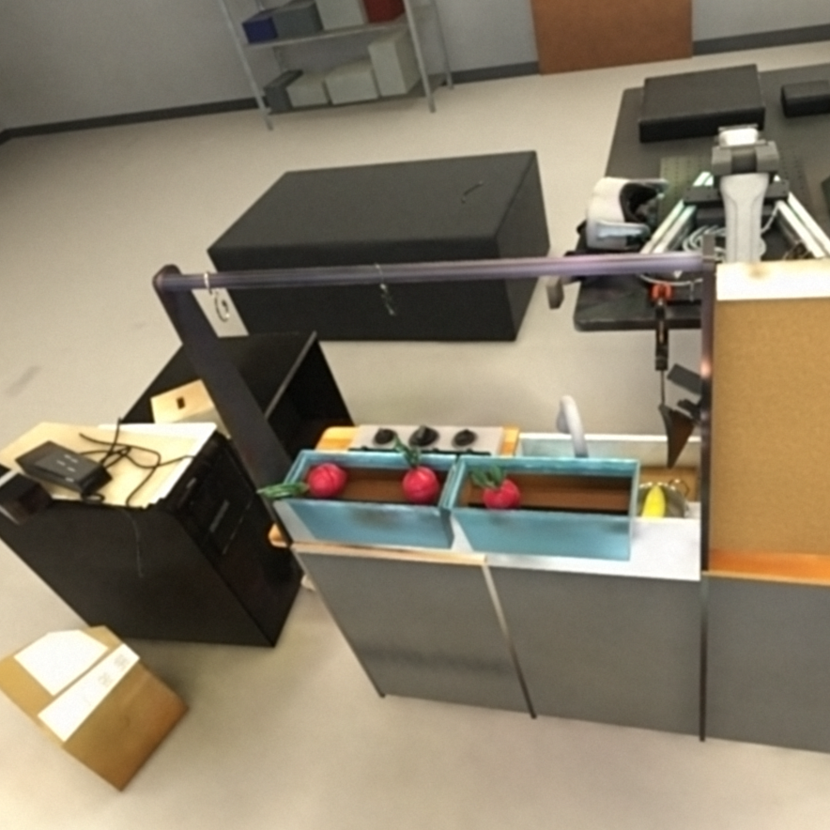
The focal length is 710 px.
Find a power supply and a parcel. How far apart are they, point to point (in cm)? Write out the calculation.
Power supply: pixel (70, 471), depth ≈ 145.6 cm
Parcel: pixel (117, 709), depth ≈ 149.1 cm
Difference across the image ≈ 50.8 cm
Depth difference = 149.1 - 145.6 = 3.5 cm
Straight-line distance = √(difference across the image² + depth difference²) = √(50.8² + 3.5²) = 50.9 cm
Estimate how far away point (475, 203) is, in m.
2.413
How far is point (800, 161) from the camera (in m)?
1.563
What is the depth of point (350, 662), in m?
1.674
